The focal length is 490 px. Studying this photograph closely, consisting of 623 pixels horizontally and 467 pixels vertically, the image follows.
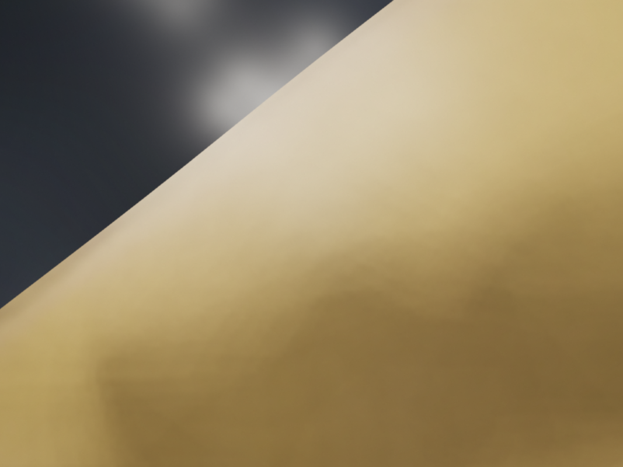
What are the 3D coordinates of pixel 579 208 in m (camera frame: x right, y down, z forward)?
(0.065, -0.006, 0.118)

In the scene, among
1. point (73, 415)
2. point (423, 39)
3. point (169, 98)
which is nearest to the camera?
point (423, 39)

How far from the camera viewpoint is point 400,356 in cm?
12.7

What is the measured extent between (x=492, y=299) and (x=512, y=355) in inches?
0.65

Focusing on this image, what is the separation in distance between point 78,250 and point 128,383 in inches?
1.44

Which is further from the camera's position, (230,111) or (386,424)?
(230,111)

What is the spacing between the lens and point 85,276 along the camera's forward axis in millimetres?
124

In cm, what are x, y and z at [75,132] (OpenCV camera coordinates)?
(-60.0, -25.8, 128.0)

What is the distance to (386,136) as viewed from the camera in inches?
4.55

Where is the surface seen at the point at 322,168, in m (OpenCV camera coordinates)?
(0.003, -0.015, 0.117)

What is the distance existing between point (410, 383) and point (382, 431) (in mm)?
15

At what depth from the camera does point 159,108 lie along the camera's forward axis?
125.8 cm

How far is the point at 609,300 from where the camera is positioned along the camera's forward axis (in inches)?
4.82

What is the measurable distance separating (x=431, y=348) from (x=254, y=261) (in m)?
0.051

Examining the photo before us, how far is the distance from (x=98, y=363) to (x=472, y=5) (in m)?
0.125

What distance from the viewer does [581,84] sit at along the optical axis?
0.367 ft

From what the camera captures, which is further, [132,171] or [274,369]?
[132,171]

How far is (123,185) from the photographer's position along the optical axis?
1305mm

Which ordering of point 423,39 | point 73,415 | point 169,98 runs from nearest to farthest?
1. point 423,39
2. point 73,415
3. point 169,98

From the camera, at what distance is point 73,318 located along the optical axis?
0.415ft

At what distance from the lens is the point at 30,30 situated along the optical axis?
1230 millimetres

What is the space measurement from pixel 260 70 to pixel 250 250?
1184mm

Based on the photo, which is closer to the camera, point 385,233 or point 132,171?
point 385,233
